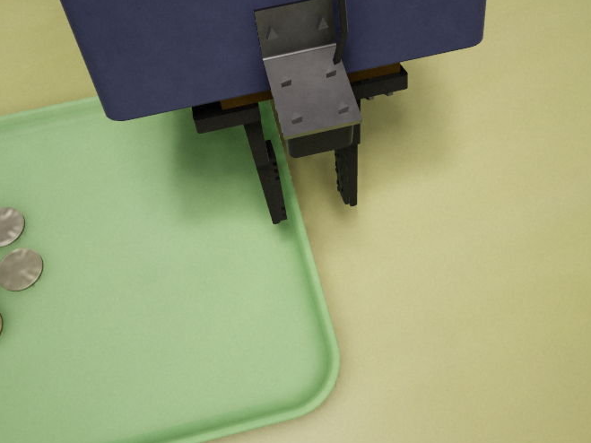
The Euclidean distance from the surface at [463, 252] to the silver token located at [11, 275] measures 235 mm.
The distance between the camera and the silver token located at [11, 275] comes out to 293 mm.
The offset in depth of the surface at [401, 356] relative to the surface at [255, 64] is 67 mm.
Between the surface at [539, 399] and the surface at [96, 188], the one closer to the camera is the surface at [539, 399].
Along the camera's viewing axis, the surface at [409, 317] is 280 mm out.
The depth at the surface at [395, 228] is 301 mm.
Along the camera's viewing axis, the surface at [463, 252] is 294 mm out.
